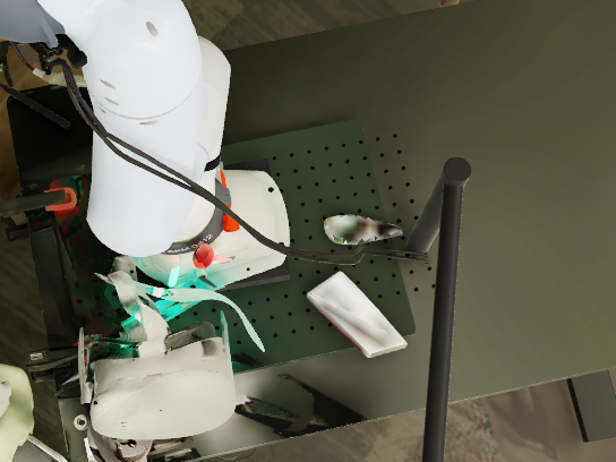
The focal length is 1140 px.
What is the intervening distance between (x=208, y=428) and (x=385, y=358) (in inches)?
12.88

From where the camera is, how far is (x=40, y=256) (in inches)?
62.47

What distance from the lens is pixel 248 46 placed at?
170.2 cm

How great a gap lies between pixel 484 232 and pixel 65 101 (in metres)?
0.636

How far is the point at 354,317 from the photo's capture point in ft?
5.071

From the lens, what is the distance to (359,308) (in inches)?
61.01

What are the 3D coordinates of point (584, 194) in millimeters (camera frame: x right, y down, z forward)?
(395, -53, 1665)

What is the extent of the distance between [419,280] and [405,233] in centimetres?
7.0

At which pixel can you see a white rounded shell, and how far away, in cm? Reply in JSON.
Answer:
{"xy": [146, 387], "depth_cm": 129.5}

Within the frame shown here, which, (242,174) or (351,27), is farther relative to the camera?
(351,27)

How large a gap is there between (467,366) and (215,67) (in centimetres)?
59.7

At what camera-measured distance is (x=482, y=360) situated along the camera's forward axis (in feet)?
5.197

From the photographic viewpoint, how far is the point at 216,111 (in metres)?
1.223

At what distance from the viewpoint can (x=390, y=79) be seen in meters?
1.700

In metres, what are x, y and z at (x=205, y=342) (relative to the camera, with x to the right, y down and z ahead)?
(-0.122, 0.133, 1.356)

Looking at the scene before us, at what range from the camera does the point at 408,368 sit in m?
1.574

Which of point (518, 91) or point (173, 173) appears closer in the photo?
point (173, 173)

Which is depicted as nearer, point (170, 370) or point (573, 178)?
point (170, 370)
